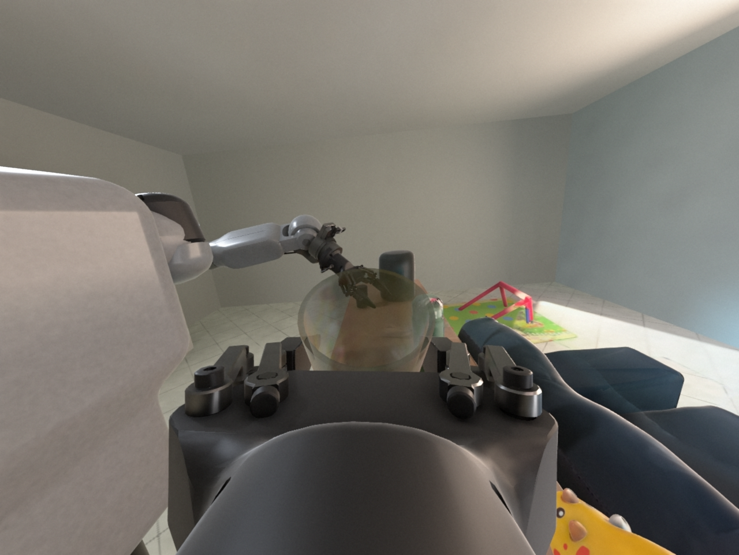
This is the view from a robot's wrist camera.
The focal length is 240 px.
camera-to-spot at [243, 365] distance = 3.6 in.
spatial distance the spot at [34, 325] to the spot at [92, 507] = 6.9 in.
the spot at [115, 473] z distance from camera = 9.0 in.
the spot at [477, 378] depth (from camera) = 2.5 in.
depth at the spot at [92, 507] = 8.3 in.
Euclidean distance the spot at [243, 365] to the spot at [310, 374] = 1.2 in.
